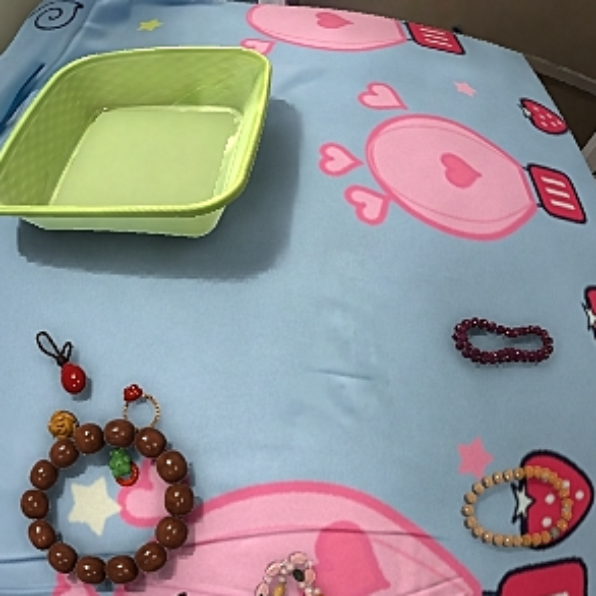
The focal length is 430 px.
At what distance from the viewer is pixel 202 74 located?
0.328 meters

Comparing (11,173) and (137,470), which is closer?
(137,470)

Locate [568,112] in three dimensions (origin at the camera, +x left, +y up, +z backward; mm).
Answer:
(-534, 384, -699)

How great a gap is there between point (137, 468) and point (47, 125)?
276 mm

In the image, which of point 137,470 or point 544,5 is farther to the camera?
point 544,5

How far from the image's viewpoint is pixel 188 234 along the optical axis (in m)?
0.280

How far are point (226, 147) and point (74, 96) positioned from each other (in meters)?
0.149

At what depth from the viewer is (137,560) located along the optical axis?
179 millimetres

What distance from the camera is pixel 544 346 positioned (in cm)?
26.9

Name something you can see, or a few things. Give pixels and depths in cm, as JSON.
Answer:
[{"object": "dark purple bead bracelet", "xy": [462, 338], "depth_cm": 26.1}, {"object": "brown wooden bead bracelet", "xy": [92, 568], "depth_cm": 17.3}, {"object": "multicolour bead necklace", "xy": [281, 584], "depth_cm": 19.0}, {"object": "green plastic basket", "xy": [171, 104], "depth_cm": 34.8}]

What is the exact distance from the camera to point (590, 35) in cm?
53.8

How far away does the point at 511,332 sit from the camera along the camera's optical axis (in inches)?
10.54

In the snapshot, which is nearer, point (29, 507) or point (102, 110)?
point (29, 507)

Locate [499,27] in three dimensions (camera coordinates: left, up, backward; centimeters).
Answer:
(-33.2, 45.2, -56.9)

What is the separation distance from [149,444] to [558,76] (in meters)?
0.837

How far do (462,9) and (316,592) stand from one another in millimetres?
755

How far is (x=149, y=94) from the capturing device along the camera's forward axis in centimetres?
34.0

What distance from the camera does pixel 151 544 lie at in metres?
0.186
